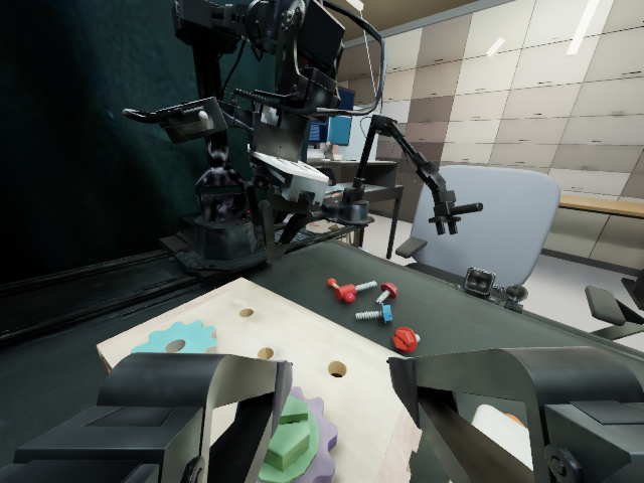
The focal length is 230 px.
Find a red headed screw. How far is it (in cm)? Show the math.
Pixel: (407, 337)
Opposite edges: (394, 334), (416, 345)
Size in pixels = √((416 - 394)² + (345 - 334)²) = 25 px
True size ≈ 3.4 cm
Distance = focal length · true size / size in pixels = 230 · 3.4 / 25 = 31.3 cm
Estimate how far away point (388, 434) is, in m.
0.124
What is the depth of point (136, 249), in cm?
58.9
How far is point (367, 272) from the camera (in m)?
0.563
